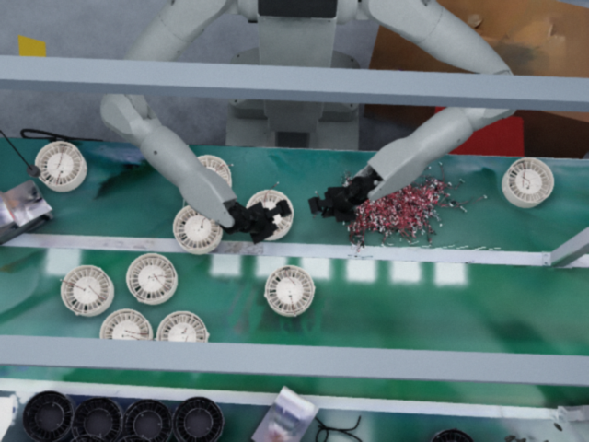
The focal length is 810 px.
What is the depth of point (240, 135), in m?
3.045
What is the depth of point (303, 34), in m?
1.934
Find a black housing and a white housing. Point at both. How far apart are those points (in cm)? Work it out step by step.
Black housing: pixel (47, 418), depth ≈ 225.5 cm
White housing: pixel (158, 275), depth ≈ 234.5 cm
Offset in the image plane ≈ 49.1 cm
Depth offset = 234.5 − 225.5 = 9.0 cm
Distance = √(offset in the image plane² + depth offset²) = √(49.1² + 9.0²) = 49.9 cm
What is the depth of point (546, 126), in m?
2.988
